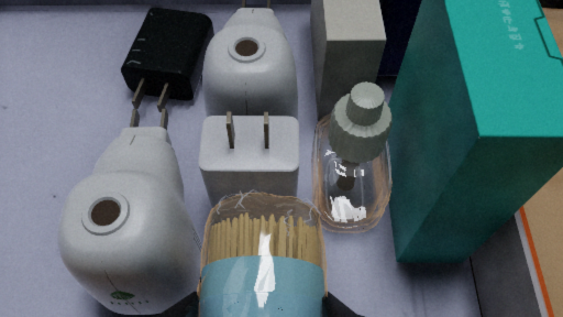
<question>How far is the black charger at [166, 73] displaced sideways from the gripper fingers (inches)? Digits only. Use signs: + is right.</question>
<answer>-1.9</answer>
<question>how far is the black charger at [166, 73] in front of gripper along the direction its pointing
Give it in inches. Digits only.</question>
<answer>2.7</answer>
<question>From the gripper's perspective, how far above or below its aim is the black charger at [166, 73] (inches)? Digits only. Use signs: + is up.</question>
<answer>+3.1</answer>
